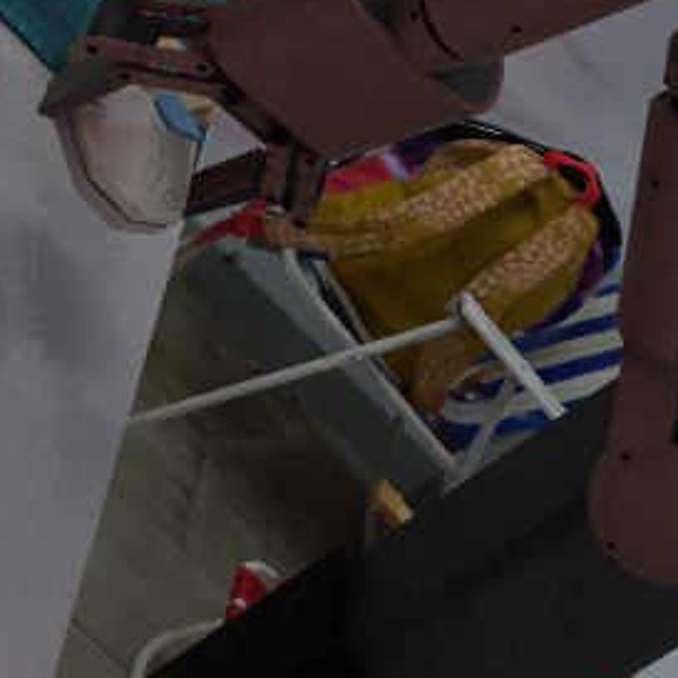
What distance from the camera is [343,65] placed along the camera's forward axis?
2.838 ft

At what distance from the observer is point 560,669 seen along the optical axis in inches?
54.23

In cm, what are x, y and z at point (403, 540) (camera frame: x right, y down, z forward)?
(4.1, 12.9, 144.9)

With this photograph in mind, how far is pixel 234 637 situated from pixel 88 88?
25.13 inches

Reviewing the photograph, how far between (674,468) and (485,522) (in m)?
0.51

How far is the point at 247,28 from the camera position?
87.4cm

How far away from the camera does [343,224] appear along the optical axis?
9.794ft

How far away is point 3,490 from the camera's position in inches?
34.52

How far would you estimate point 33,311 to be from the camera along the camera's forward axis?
973mm

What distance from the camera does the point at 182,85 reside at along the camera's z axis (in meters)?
0.91

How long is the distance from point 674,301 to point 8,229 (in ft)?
1.04

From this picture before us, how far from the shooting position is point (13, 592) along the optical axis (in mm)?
844

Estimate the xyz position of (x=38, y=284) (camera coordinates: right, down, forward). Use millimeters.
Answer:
(-133, -24, 990)

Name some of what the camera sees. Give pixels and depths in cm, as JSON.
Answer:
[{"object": "yellow backpack", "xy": [485, 202], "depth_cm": 295.7}]
